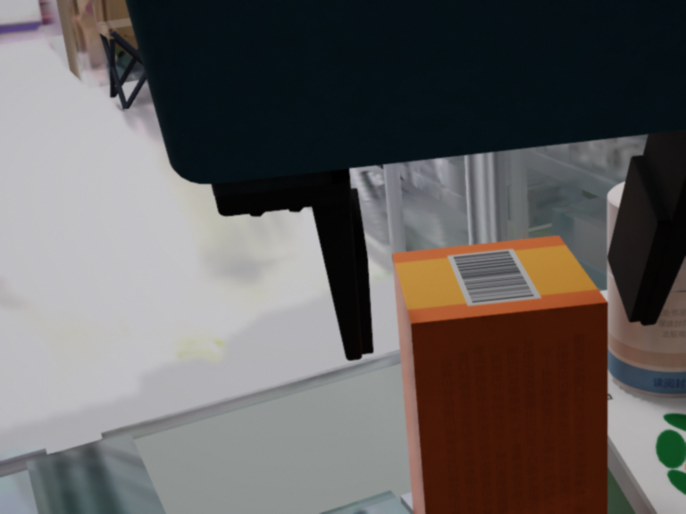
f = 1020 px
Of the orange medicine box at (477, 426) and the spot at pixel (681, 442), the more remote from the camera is the spot at pixel (681, 442).
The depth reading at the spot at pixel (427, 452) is 26 cm.
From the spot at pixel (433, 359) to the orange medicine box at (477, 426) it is 2 cm.
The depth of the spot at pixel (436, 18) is 17 cm.
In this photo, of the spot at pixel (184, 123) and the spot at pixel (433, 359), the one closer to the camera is the spot at pixel (184, 123).
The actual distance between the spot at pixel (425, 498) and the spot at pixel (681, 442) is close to 10 cm.
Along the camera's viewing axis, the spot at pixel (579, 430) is 26 cm out.
